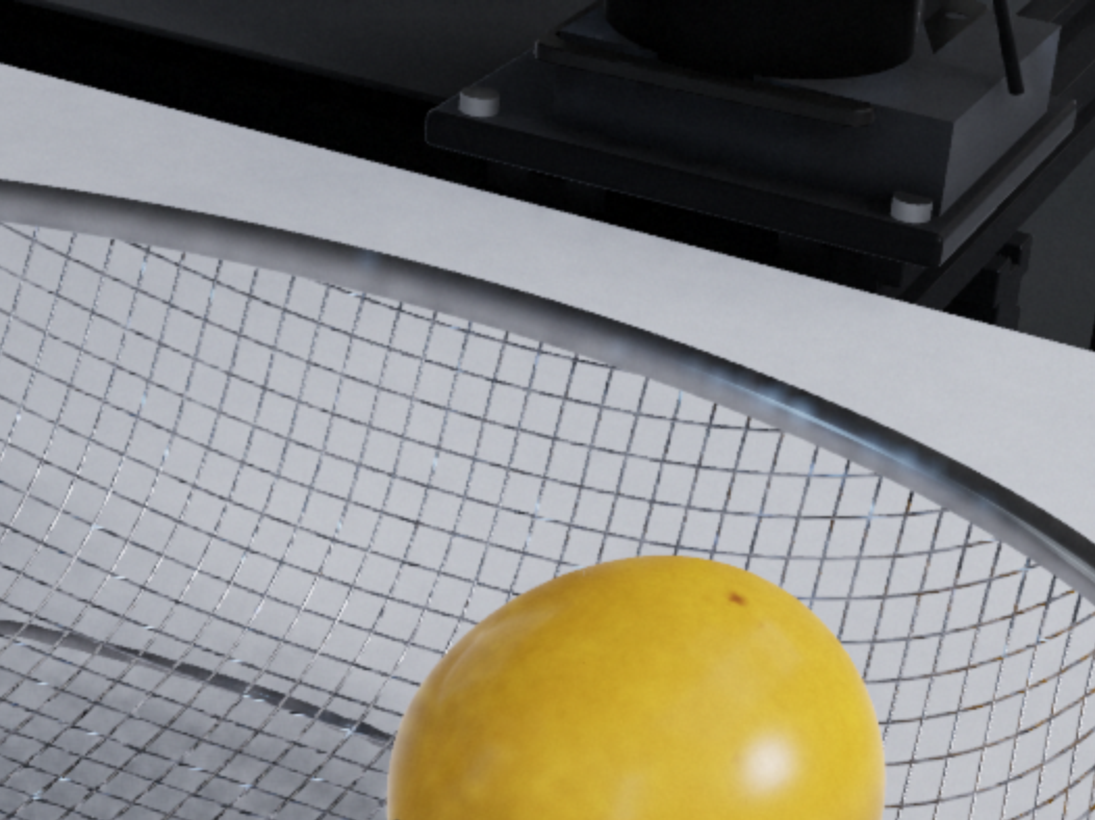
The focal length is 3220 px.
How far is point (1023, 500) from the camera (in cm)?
45.2
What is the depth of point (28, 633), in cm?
50.5
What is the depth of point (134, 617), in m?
0.536
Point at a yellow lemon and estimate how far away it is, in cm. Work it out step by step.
Position in the image: (602, 746)
Edges: (387, 777), (884, 777)
Span in pixels = 884 - 387 = 497 px
Actual span: about 6.3 cm
Distance from the camera = focal length * actual span / span in pixels = 3220 * 6.3 / 497 = 40.8 cm
